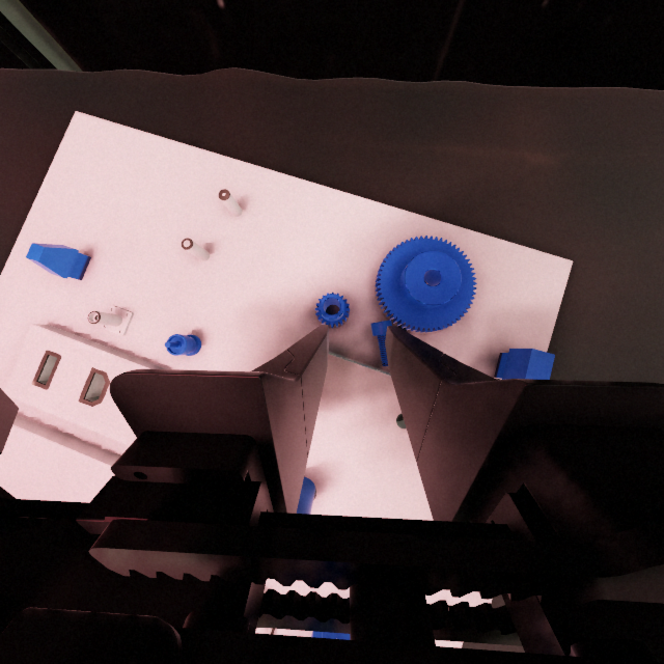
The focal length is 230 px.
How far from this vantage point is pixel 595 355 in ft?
0.499

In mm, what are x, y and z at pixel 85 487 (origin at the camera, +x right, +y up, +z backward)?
(-157, -99, -144)

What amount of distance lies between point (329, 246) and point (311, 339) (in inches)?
3.74

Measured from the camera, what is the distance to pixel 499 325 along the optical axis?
0.491ft

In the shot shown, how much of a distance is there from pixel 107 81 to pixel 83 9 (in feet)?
1.710

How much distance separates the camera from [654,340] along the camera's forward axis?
0.496 feet

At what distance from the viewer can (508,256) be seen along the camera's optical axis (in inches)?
6.02

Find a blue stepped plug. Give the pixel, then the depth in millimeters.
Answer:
(189, 340), 146 millimeters

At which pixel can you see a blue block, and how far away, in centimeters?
(63, 258), 15.0 centimeters

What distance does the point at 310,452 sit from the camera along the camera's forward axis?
0.443 feet

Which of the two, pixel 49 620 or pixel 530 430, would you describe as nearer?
pixel 49 620

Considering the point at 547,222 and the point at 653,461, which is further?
the point at 547,222

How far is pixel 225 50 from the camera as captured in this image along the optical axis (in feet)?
1.558

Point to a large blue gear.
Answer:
[446,292]

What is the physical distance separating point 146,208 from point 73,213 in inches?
2.25

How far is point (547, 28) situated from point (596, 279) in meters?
0.677

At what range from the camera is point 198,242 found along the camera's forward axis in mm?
164

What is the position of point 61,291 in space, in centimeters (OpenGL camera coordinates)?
(-19.7, 3.0, -16.5)

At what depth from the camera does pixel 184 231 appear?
0.165 m

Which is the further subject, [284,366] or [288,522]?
[284,366]
